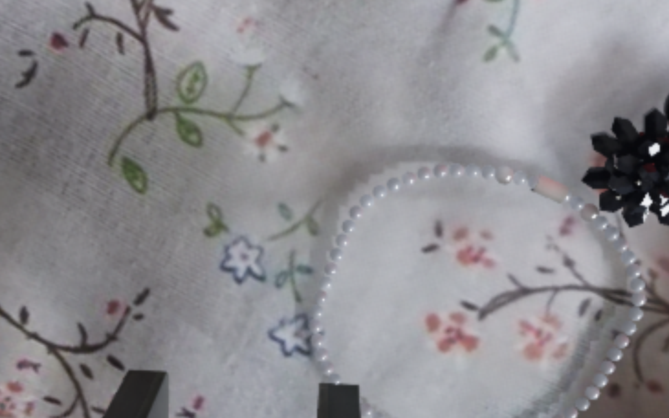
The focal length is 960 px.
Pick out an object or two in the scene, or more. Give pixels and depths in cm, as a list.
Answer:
- small bead bracelet (558,193): 18.7 cm
- black flower ring (635,178): 18.1 cm

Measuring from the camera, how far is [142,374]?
154 millimetres

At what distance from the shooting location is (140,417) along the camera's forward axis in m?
0.140

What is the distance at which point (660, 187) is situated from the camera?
0.180 m

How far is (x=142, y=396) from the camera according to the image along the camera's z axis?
146 millimetres

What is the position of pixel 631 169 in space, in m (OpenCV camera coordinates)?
(0.054, -0.007, 0.180)

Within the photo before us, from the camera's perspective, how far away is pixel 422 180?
18.7cm

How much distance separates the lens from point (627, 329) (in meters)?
0.195

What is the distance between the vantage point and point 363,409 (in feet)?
0.644

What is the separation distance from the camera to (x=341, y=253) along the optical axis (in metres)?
0.189
